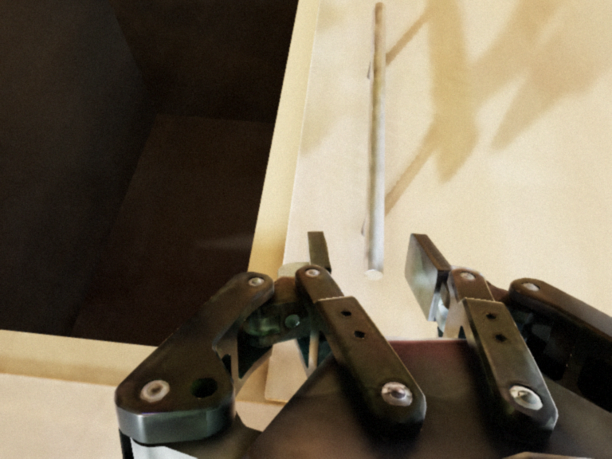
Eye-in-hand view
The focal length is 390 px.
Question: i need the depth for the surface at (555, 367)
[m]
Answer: approximately 0.122m

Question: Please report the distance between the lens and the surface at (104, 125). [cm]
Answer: approximately 68.6cm

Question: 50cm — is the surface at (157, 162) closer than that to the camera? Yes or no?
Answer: no

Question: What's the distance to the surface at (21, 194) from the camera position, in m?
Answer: approximately 0.512m

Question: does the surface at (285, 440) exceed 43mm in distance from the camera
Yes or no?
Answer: yes

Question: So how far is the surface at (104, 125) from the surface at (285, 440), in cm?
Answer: approximately 74.4cm

